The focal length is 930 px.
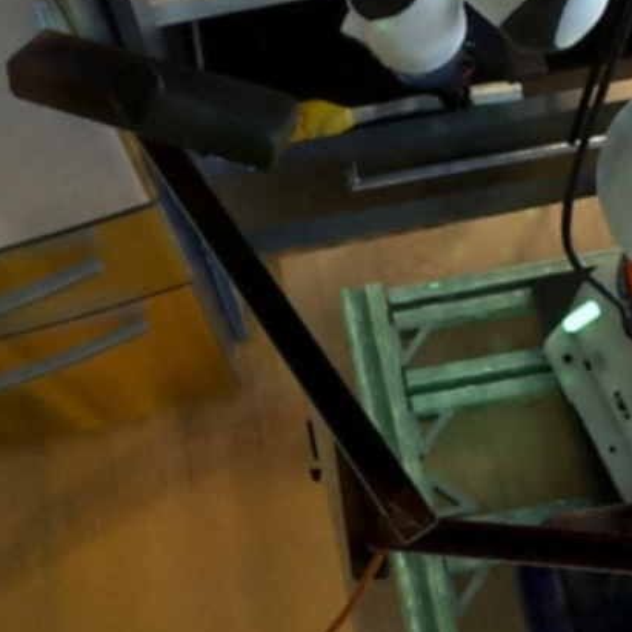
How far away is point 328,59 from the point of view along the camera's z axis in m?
1.14

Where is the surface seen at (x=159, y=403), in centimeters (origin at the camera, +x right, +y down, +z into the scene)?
(-27.9, 15.1, 163.4)

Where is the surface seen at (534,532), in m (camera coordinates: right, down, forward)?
(0.113, 0.112, 0.511)

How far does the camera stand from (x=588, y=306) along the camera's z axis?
72.3 cm

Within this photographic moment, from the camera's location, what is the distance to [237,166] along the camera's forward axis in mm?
944

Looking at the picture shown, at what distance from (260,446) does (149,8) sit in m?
0.95

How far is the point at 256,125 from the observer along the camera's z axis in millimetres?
505

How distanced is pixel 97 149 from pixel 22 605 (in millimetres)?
1121

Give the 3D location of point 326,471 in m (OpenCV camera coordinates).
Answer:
(0.007, 0.134, 0.831)

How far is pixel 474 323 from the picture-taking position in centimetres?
85.8

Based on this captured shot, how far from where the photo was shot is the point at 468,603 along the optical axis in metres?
0.76

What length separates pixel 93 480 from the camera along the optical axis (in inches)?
66.97

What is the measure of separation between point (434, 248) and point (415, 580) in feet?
0.99

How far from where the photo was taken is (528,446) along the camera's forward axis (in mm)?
831

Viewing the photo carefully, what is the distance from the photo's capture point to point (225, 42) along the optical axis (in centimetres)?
114.8
